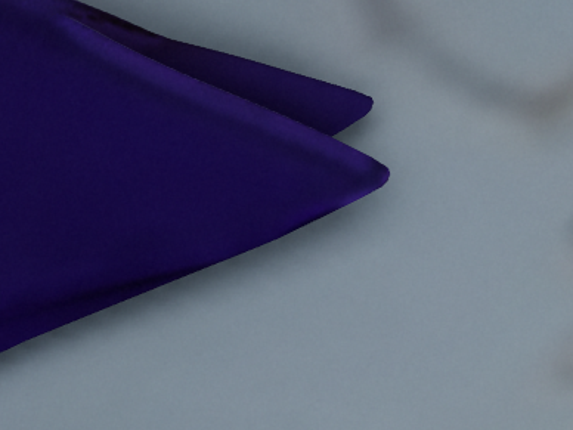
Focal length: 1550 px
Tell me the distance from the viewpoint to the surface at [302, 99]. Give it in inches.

21

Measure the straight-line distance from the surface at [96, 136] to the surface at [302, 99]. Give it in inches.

3

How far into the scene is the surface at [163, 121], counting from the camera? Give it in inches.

20

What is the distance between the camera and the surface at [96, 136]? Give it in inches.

20

